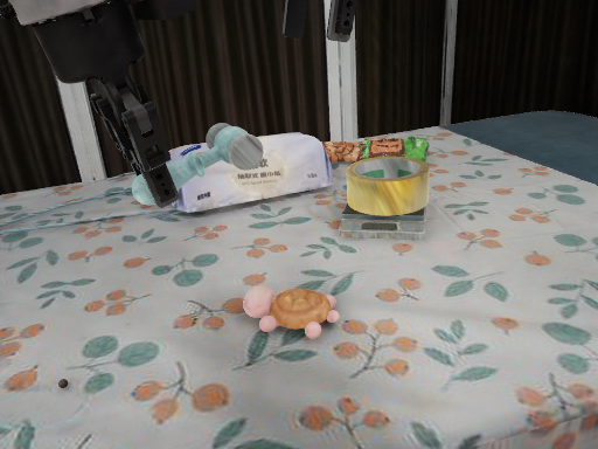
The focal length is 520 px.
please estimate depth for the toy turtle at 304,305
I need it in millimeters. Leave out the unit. 437
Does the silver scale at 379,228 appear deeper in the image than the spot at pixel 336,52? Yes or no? no
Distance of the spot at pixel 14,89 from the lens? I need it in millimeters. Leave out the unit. 960
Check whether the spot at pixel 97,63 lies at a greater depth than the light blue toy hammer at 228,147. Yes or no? no
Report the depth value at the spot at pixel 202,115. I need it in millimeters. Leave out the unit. 1090
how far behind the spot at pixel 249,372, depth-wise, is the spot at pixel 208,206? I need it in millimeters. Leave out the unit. 300
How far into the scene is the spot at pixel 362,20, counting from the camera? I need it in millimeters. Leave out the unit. 1101
